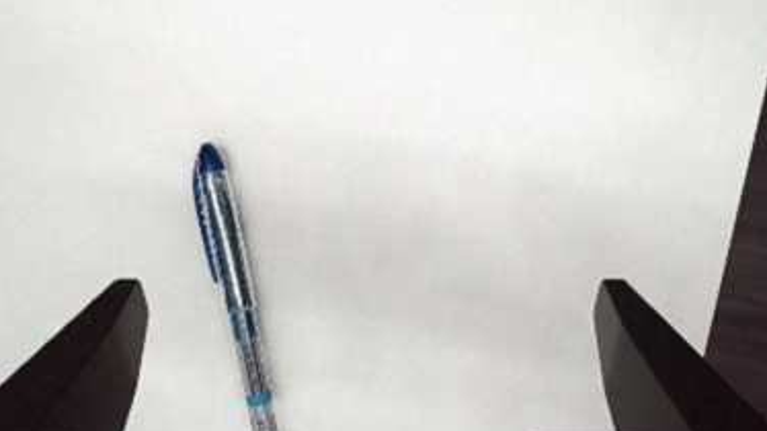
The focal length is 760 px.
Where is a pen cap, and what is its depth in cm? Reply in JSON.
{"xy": [220, 245], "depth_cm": 28.2}
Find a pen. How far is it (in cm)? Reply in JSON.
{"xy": [257, 380], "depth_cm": 29.1}
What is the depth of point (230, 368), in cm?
30.2
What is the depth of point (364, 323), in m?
0.297
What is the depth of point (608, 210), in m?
0.288
